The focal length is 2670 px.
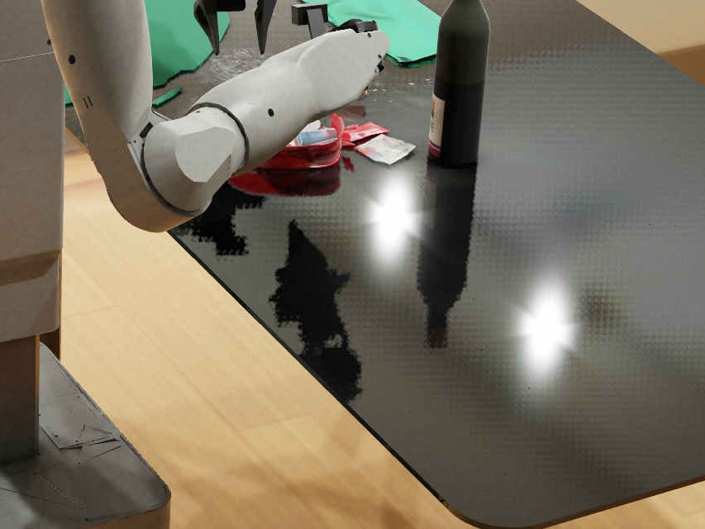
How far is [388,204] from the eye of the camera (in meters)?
3.50

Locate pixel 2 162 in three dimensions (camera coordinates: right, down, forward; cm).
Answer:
(-44.6, -13.0, 339.3)

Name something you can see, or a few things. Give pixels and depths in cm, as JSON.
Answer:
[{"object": "white printed sachet", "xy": [381, 147], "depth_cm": 363.1}, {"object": "dark wine bottle", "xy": [459, 26], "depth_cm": 350.7}]

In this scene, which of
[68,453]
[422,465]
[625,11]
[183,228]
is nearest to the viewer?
[422,465]

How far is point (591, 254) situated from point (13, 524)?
2.760ft

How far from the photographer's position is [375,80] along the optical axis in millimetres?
3833

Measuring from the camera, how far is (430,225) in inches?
136.08

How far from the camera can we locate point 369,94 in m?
3.79

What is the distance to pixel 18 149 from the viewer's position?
133.72 inches

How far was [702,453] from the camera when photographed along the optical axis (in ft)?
9.90

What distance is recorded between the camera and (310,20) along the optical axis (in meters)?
3.45

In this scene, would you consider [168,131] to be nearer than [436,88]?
Yes

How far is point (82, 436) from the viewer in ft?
12.22

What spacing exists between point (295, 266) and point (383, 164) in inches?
12.57

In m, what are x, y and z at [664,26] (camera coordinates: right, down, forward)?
(0.538, -0.409, 4.599)

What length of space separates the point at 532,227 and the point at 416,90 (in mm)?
423

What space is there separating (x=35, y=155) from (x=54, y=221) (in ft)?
0.34

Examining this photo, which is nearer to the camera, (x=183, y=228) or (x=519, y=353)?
(x=519, y=353)
